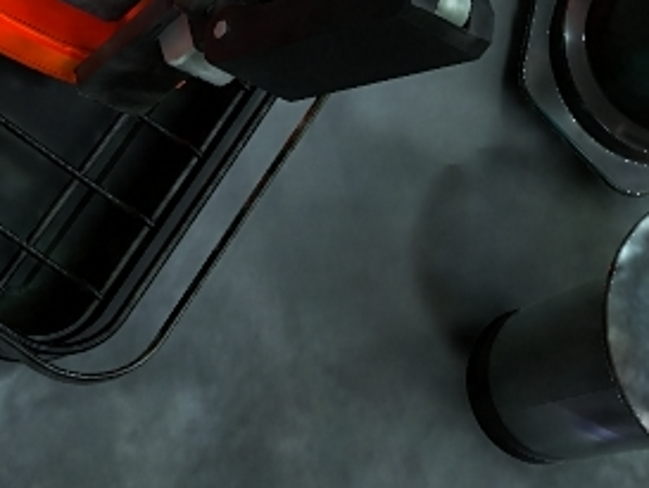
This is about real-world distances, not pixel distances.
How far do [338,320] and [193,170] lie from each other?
0.291ft

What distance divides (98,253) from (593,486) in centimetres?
19.4

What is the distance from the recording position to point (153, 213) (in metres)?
0.476

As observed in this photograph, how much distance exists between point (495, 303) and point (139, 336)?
0.424ft

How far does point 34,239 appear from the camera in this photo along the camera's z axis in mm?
468

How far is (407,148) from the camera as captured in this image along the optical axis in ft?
1.847

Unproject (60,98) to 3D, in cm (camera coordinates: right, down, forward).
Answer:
(-8.5, -4.7, 50.5)

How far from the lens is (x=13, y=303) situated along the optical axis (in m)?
0.484

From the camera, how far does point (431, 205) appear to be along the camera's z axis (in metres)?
0.561

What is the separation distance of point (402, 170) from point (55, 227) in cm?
13.2

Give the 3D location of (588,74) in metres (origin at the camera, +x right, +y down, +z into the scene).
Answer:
(0.092, -0.059, 0.566)

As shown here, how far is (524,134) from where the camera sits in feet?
1.901

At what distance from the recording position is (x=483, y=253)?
1.851 feet

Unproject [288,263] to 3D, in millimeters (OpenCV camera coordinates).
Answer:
(-12, 6, 539)

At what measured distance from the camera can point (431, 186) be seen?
22.16 inches

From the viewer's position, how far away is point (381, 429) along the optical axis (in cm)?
53.8
